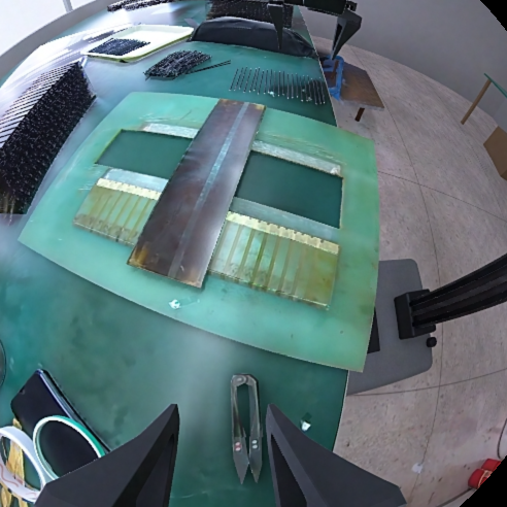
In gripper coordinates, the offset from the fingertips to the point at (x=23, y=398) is 19.6cm to the left, 7.6cm down and 3.7cm forward.
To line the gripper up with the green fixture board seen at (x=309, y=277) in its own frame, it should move 7.4cm to the right and 3.6cm up.
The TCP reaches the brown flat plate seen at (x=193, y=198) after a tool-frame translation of 2.9cm to the left, 10.4cm up and 15.0cm forward.
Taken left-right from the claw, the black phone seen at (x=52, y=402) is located 15.5cm to the left.
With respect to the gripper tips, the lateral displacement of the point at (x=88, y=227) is 14.2cm to the left.
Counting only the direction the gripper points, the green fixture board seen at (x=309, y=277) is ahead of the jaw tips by 10.9cm.
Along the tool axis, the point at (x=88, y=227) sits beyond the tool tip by 14.3cm.
